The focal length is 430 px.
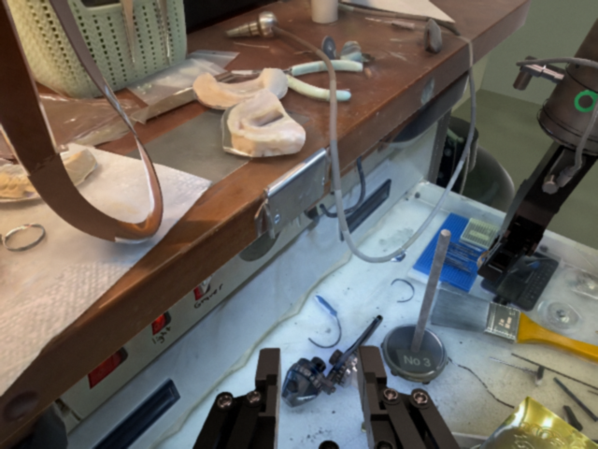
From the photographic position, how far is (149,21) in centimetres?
40.1

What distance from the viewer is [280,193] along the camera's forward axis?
29.9 cm

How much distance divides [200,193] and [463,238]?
0.44 meters

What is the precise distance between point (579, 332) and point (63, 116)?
0.60m

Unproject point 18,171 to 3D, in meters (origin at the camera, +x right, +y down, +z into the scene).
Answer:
(-0.191, -0.036, 0.293)

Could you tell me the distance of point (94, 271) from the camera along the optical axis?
23.8cm

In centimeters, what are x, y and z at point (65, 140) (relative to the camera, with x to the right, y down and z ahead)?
(-18.5, -6.6, 34.2)

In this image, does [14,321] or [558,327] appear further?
[558,327]

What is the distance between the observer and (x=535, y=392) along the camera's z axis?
464 millimetres

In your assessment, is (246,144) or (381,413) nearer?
(381,413)

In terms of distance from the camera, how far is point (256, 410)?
0.14 meters

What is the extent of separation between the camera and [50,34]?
34.9cm

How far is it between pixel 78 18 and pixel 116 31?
1.33 inches

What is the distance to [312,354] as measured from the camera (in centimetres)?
50.8

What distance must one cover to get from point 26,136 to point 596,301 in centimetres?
62.8

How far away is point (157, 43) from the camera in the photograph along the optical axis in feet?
1.37

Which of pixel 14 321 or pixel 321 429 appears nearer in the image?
pixel 14 321
